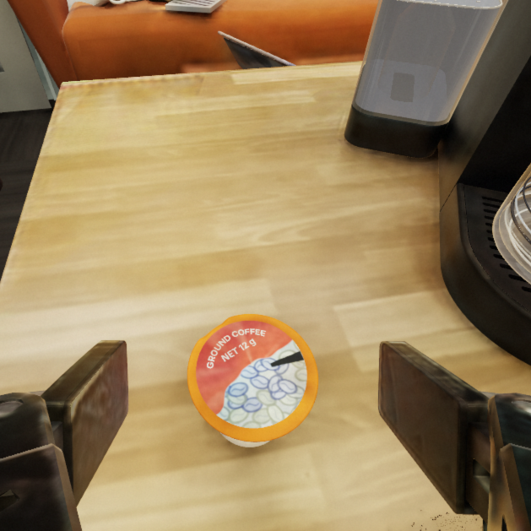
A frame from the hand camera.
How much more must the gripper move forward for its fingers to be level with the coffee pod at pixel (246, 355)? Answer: roughly 0.032 m
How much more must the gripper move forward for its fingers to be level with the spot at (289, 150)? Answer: roughly 0.215 m
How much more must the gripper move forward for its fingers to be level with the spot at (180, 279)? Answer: roughly 0.113 m
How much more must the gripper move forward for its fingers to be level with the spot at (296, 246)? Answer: roughly 0.134 m
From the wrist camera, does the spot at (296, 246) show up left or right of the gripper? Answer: right
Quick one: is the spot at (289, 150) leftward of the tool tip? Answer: nope
